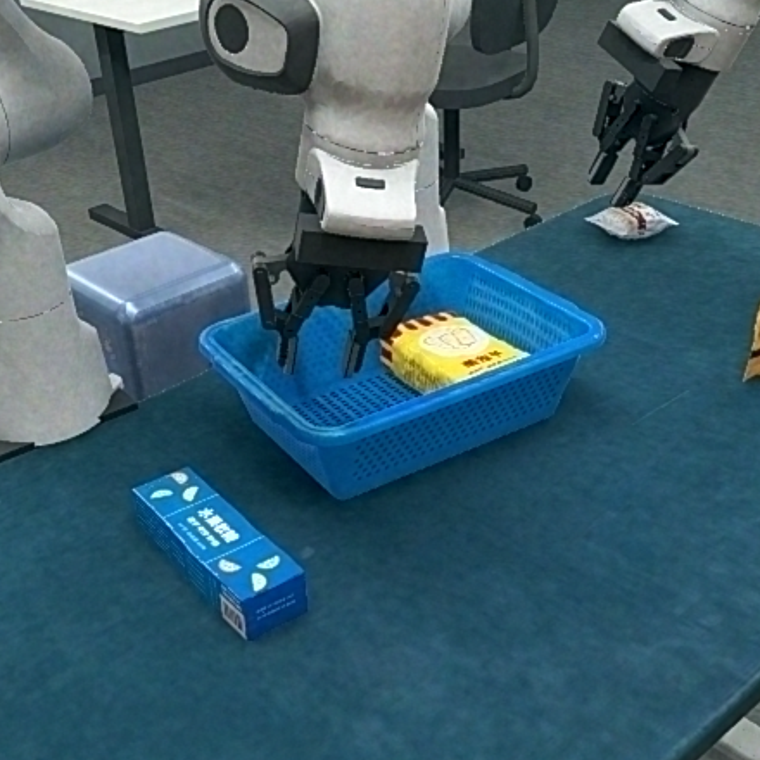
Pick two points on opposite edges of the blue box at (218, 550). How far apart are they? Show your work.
Physical size ~ 7.3 cm
Edges: (188, 581), (248, 521)
Size in pixels = sqrt((248 - 188)**2 + (581 - 521)**2) = 85 px
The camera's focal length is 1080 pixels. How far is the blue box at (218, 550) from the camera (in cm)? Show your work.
Distance from the camera = focal length * physical size / size in pixels = 1080 * 7.3 / 85 = 92.8 cm
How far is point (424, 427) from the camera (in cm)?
101.9
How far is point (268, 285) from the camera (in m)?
0.84
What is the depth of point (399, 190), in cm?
74.8
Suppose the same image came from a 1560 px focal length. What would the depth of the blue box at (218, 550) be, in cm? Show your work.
Distance from the camera = focal length * physical size / size in pixels = 1560 * 7.3 / 85 = 134.0 cm
